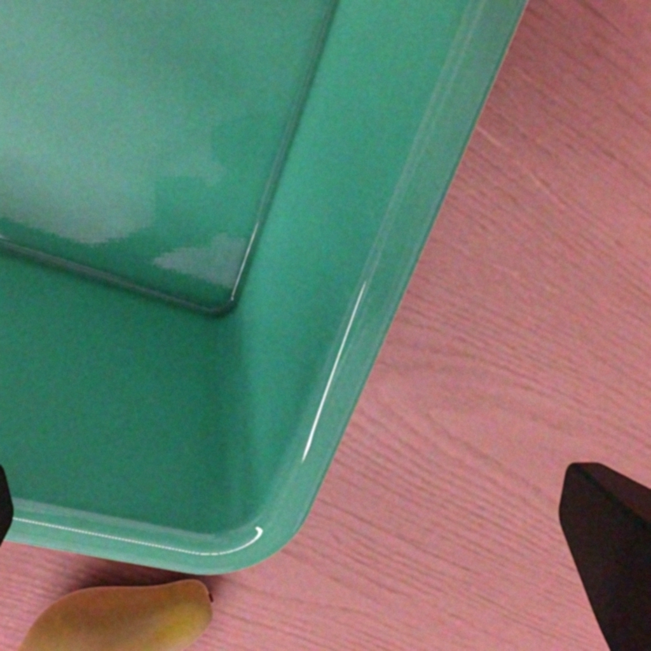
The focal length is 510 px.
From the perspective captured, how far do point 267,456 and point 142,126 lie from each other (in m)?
0.151

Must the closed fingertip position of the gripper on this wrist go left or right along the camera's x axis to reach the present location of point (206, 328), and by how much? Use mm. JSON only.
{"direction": "left", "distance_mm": 46}

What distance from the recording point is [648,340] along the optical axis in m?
0.276

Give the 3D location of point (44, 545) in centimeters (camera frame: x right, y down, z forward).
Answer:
(-6.8, 5.3, 12.3)

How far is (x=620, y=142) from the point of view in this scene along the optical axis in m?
0.240

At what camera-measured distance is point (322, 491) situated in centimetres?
28.2

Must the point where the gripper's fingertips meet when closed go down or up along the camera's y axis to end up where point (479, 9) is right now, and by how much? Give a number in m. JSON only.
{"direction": "up", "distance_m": 0.085}

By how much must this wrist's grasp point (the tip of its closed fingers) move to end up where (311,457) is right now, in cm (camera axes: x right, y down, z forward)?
(0.3, 0.7, 4.8)

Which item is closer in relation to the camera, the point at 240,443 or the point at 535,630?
the point at 240,443

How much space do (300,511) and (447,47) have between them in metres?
0.110

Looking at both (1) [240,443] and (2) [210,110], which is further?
(2) [210,110]

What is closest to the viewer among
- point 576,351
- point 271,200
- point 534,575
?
point 271,200

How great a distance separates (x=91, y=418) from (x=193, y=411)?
0.032 meters

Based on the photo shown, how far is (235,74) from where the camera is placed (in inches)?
8.20

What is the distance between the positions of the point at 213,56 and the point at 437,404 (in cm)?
19.5

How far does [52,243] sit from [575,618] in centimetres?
38.0

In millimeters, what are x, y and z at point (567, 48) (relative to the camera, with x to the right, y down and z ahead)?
(106, -121, 224)

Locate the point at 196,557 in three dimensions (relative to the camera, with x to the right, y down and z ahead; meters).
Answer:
(-0.032, 0.058, 0.129)

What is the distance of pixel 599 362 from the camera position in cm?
27.7

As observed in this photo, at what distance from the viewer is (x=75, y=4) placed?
0.195 meters

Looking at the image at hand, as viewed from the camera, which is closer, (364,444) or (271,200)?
(271,200)

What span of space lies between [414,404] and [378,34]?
0.181 m

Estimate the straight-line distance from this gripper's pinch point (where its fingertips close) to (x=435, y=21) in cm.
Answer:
10.0

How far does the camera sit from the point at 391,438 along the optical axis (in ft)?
0.908

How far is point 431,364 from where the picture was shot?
0.265 metres

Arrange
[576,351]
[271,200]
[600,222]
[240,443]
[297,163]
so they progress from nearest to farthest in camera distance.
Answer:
[240,443] → [297,163] → [271,200] → [600,222] → [576,351]

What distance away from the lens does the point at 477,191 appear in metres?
0.240
